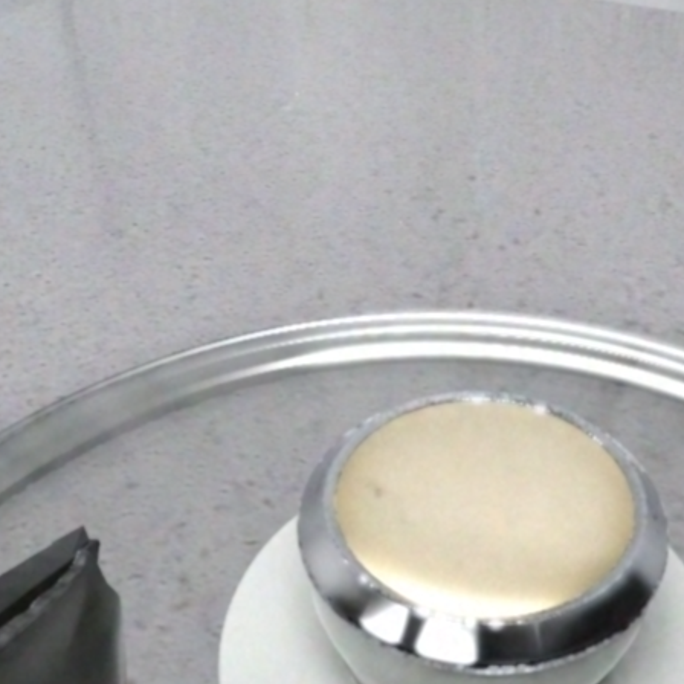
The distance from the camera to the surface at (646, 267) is 28.2 cm.
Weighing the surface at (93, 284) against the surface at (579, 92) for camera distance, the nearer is the surface at (93, 284).
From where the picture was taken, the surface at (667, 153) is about 34.4 cm away.
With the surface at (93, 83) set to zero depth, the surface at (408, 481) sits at -27.5 cm.
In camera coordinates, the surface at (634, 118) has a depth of 36.9 cm.
